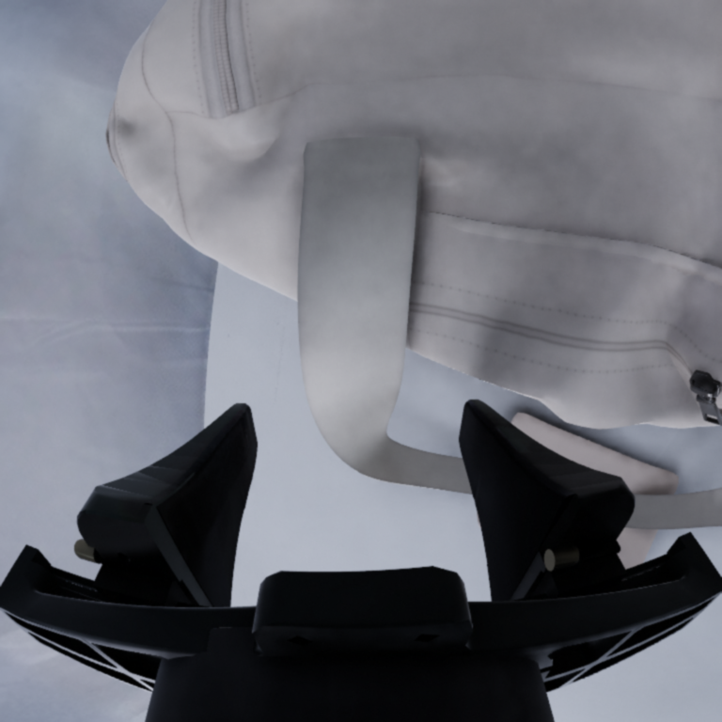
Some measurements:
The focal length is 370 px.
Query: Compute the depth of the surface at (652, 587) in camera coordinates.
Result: 4.5 centimeters
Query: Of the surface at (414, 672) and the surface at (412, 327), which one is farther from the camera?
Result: the surface at (412, 327)
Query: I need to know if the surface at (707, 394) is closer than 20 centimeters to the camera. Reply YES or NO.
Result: YES
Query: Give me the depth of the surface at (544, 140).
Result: 10.5 centimeters
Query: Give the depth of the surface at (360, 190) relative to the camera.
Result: 11.3 centimeters
